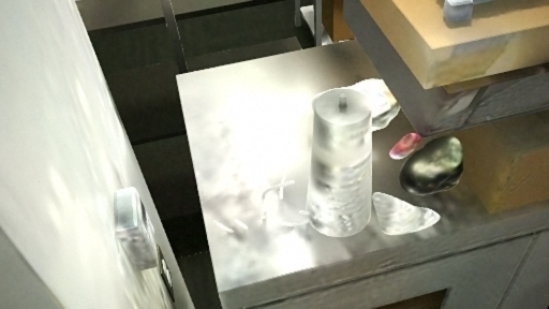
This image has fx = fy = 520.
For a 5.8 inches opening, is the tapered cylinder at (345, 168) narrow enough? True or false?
true

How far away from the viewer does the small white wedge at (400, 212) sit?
24.4 inches

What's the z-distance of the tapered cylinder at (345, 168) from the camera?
23.3 inches

